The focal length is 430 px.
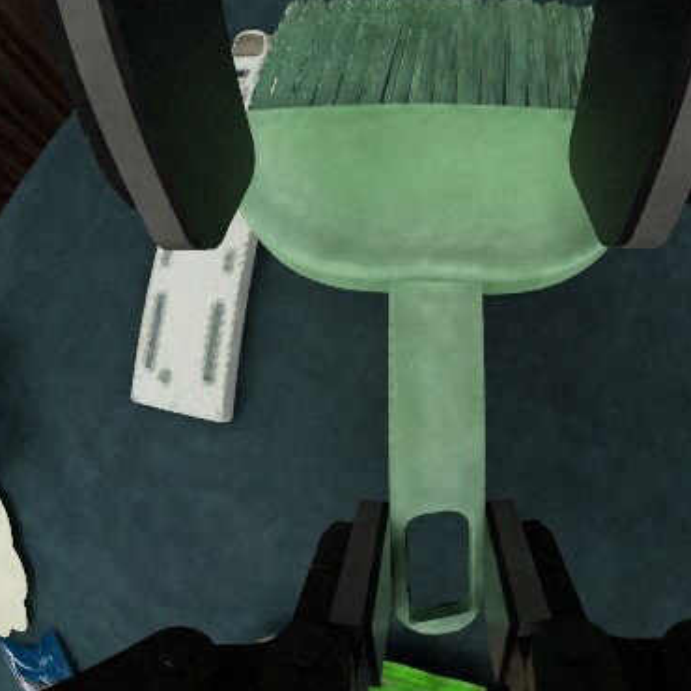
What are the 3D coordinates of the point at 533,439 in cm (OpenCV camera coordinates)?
(9.4, 5.3, 20.8)

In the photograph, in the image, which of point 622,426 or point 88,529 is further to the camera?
point 88,529

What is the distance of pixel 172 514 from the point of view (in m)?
0.238

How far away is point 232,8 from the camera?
0.971ft

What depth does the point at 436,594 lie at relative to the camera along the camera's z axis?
0.206 m

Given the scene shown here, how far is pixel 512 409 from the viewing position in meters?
0.212

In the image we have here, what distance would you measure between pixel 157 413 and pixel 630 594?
0.956 ft

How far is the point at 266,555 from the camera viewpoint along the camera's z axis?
225 millimetres

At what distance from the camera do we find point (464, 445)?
0.283 feet

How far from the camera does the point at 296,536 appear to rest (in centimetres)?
22.4

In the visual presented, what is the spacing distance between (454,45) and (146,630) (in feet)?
1.169

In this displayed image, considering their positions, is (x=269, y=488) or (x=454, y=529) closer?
(x=454, y=529)

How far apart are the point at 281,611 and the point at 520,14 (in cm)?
30.5

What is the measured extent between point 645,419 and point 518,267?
17.7 centimetres

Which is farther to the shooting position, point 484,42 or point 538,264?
point 484,42

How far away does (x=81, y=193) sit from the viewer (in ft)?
0.943

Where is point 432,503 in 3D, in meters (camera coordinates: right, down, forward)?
(0.016, 0.033, 0.085)
